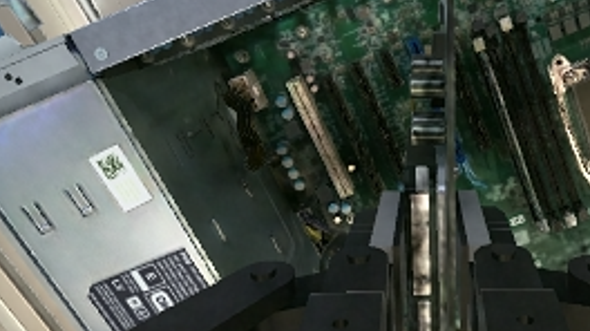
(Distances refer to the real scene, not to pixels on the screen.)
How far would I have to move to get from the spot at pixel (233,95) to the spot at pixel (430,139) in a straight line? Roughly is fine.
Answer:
23 cm
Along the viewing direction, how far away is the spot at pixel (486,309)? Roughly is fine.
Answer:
8 cm
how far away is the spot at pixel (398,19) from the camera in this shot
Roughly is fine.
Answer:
36 cm
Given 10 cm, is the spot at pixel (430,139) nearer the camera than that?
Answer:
no
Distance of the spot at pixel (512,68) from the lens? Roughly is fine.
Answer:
35 cm
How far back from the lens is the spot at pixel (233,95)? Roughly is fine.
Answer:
36 cm
